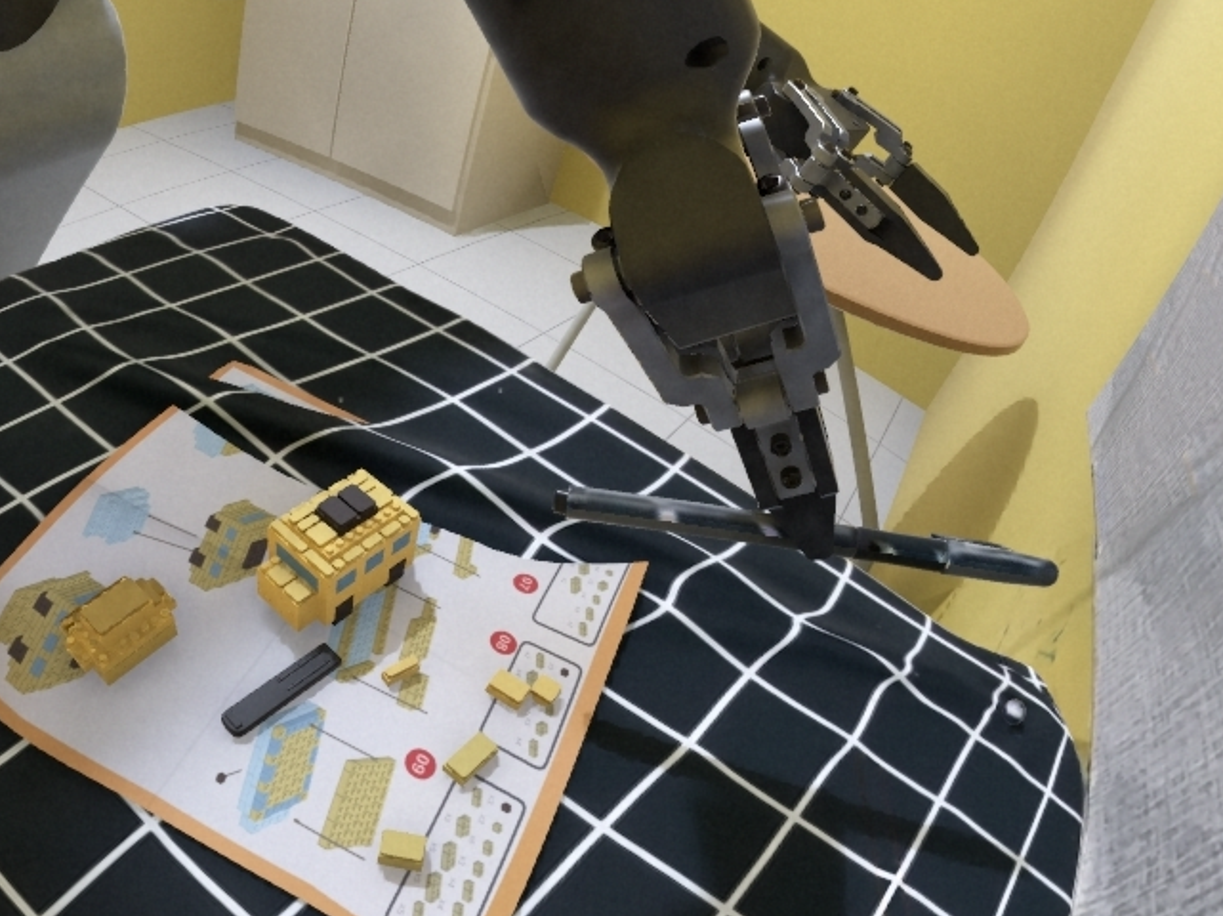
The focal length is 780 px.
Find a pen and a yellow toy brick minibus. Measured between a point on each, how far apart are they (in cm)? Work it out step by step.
Pen: at (647, 516), depth ≈ 21.1 cm
Yellow toy brick minibus: at (346, 548), depth ≈ 22.0 cm
Difference in the image plane ≈ 8.6 cm
Depth difference = 22.0 - 21.1 = 0.9 cm
Total distance = √(difference in the image plane² + depth difference²) = √(8.6² + 0.9²) = 8.6 cm
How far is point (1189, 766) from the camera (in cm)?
22.4
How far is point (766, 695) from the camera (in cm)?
26.3
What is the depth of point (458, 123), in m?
1.784
